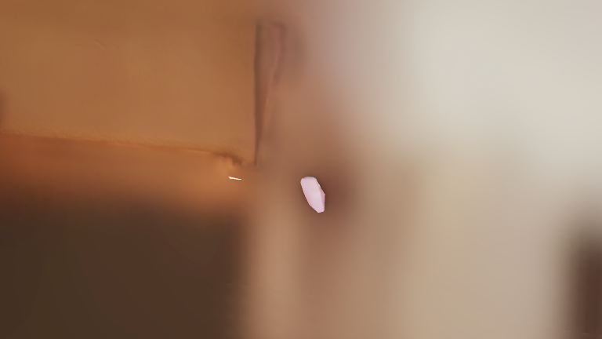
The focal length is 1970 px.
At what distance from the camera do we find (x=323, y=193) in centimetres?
368.6

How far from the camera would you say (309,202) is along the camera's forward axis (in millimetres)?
3704

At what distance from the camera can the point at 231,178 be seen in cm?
375.9

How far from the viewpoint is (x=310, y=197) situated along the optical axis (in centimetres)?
368.9

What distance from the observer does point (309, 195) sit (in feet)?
12.096

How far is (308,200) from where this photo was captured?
12.138 ft

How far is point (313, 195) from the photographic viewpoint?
12.069 ft

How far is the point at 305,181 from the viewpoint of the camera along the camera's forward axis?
3694 mm

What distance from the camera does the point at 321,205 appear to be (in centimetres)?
369.1
